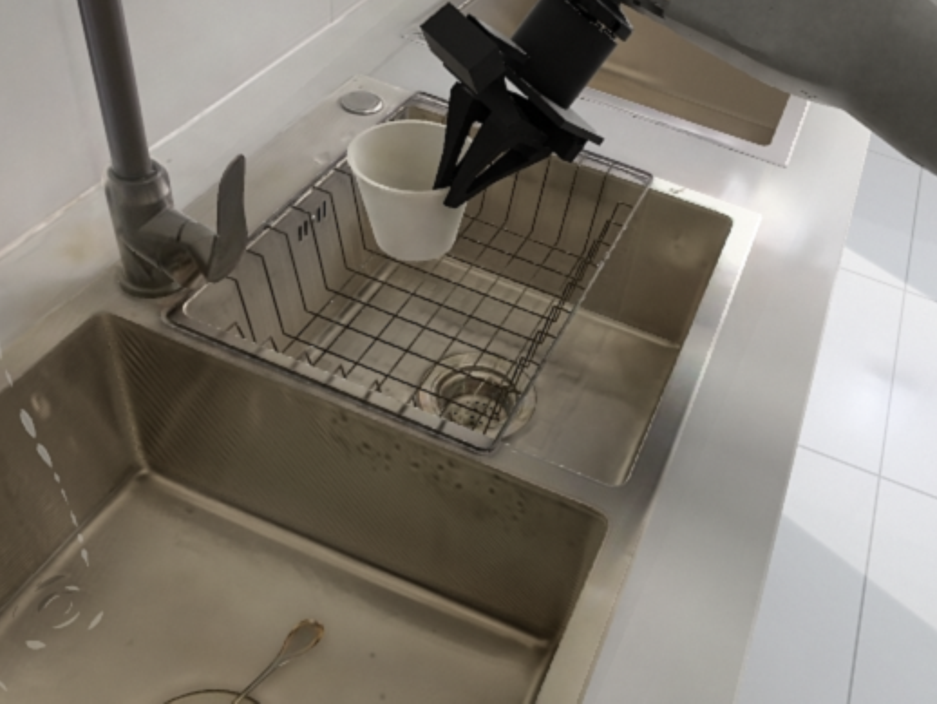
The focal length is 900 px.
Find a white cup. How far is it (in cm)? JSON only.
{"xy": [418, 221], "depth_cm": 62.5}
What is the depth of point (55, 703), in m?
0.596
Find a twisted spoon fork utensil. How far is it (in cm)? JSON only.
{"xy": [293, 641], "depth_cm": 65.0}
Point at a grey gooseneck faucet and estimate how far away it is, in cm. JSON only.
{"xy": [196, 259], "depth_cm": 60.0}
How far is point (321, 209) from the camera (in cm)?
78.9
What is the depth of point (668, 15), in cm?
53.4
